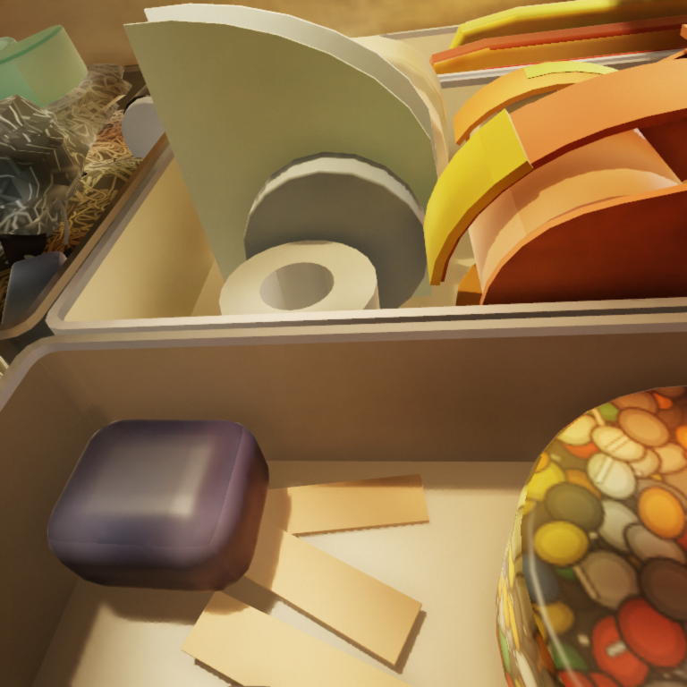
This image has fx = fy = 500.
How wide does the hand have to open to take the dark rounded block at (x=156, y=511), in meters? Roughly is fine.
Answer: 0.05 m wide.
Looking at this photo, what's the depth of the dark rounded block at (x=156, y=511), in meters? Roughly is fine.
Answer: Its depth is about 0.11 m.
